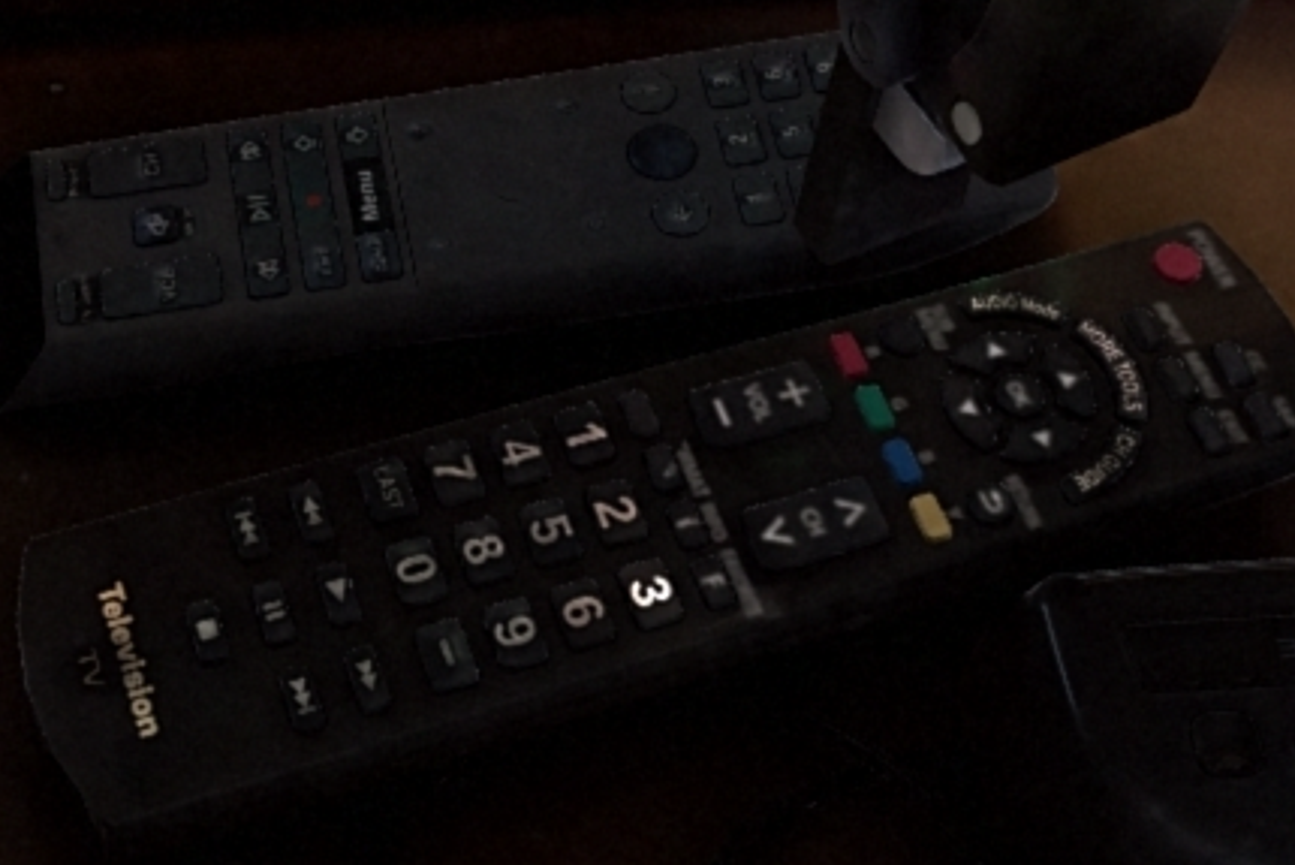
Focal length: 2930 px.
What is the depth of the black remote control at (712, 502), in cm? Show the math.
Actual span ≈ 21.2 cm
Edges: (27, 717), (1291, 321)
Apparent span = √((1291 - 27)² + (717 - 321)²) = 1325 px
Distance from the camera = focal length × actual span / apparent span = 2930 × 21.2 / 1325 = 46.9 cm
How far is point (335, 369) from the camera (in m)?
0.494
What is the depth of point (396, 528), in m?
0.445
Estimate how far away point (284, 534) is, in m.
0.442
